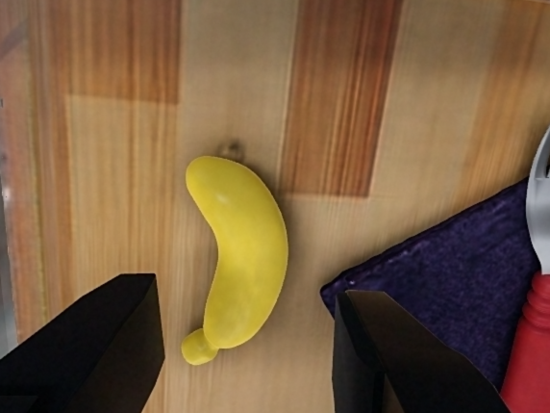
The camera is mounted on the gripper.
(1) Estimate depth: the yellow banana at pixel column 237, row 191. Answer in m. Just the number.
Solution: 0.102
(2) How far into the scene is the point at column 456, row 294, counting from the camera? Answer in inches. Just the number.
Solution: 5.4
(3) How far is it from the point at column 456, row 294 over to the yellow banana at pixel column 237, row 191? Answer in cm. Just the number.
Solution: 8.8
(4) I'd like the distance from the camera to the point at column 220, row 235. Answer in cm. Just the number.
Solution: 10.7
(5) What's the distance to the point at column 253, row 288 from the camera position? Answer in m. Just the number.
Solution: 0.111
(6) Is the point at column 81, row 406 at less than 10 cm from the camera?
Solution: yes
